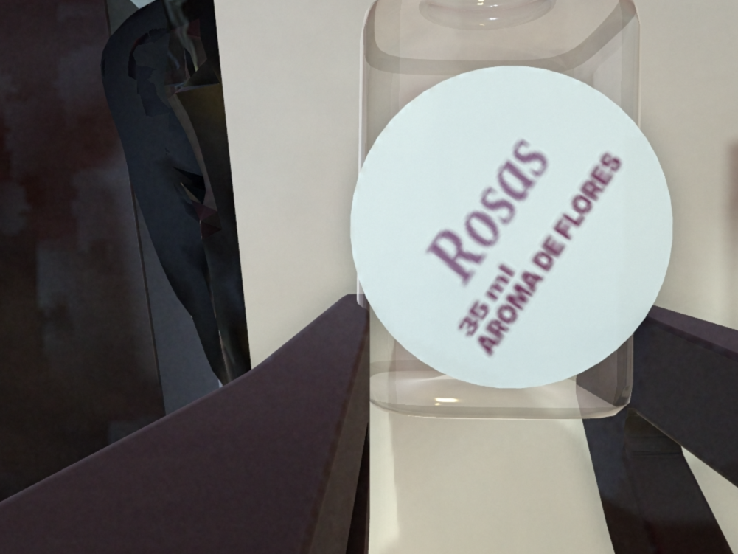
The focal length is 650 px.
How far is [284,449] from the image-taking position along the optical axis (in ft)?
0.098

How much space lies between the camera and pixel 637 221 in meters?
0.060

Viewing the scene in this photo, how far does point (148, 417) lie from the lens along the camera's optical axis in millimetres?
674

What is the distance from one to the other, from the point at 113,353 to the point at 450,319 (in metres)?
0.675

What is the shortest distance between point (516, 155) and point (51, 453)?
734 mm

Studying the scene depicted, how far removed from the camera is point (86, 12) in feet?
2.169

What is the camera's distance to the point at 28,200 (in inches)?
26.37

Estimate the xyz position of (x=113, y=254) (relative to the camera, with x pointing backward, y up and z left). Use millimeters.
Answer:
(-669, 24, 263)

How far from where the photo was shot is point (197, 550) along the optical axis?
2.2 cm

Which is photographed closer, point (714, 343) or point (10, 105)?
point (714, 343)

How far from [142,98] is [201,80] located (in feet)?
0.253

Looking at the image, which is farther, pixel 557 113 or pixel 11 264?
pixel 11 264

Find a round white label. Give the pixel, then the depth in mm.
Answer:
(499, 215), 60 mm

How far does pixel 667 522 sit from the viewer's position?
0.062 metres

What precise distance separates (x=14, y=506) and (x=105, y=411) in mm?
713

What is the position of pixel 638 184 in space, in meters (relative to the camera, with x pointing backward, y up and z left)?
(-0.060, 0.009, -0.025)

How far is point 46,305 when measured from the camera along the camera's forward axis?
2.209 ft

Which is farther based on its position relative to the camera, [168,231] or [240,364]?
[168,231]
